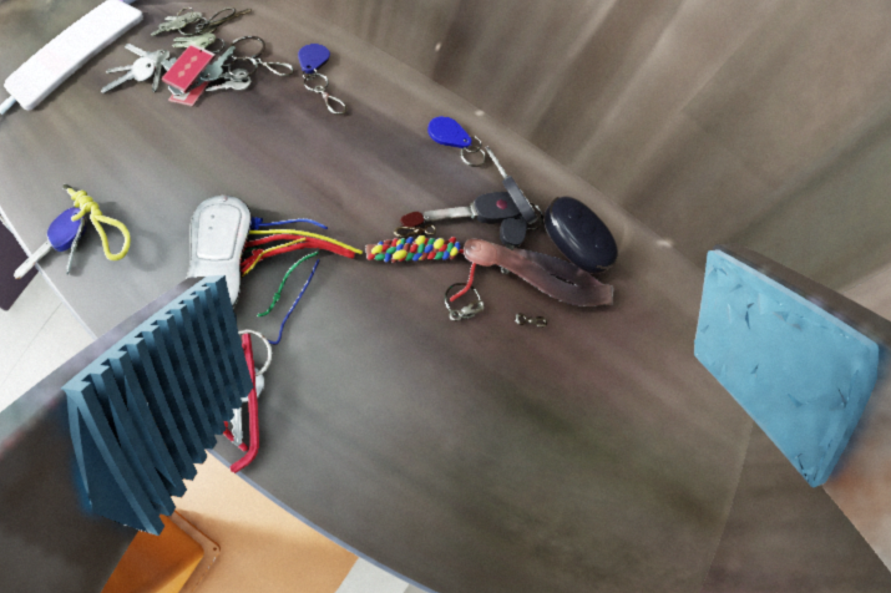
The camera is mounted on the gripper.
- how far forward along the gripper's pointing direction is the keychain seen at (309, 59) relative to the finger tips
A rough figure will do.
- 0.33 m
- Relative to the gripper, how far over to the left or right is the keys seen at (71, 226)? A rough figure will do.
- left: 0.28 m
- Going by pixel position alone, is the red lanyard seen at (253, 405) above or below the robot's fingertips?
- below
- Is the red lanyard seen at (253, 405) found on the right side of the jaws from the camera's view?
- nope
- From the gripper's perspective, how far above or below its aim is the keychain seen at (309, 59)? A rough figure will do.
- up: 0.10 m
